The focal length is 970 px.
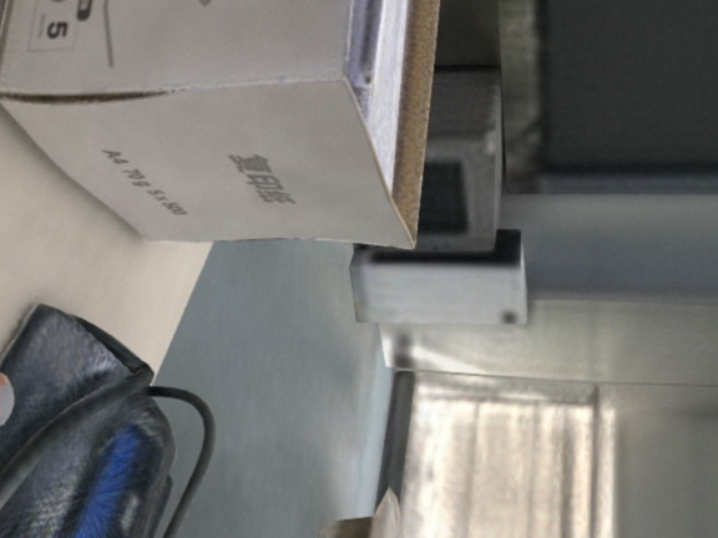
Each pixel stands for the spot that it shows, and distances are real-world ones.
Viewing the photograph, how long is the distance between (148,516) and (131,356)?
0.109 meters

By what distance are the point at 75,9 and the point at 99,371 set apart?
0.233m

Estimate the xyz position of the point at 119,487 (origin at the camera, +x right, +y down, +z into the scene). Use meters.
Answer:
(-0.155, 0.142, 0.626)

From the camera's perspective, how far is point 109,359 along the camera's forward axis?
0.654 meters

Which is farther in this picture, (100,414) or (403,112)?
(403,112)

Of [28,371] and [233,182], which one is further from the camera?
[233,182]

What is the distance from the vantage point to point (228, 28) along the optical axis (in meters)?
0.540

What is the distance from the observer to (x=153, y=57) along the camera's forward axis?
0.550m

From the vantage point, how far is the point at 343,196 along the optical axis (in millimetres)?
642

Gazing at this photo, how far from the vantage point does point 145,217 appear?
73.1 cm

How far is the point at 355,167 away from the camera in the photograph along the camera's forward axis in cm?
60.1

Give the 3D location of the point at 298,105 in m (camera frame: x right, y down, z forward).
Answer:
(-0.034, -0.092, 0.547)

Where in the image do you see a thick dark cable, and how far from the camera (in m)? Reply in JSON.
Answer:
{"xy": [52, 430], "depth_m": 0.572}

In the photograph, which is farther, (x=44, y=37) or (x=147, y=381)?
(x=147, y=381)

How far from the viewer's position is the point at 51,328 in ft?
2.040

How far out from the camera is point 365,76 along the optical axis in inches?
21.11

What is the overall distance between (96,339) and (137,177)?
0.380ft

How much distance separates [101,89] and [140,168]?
0.087 metres
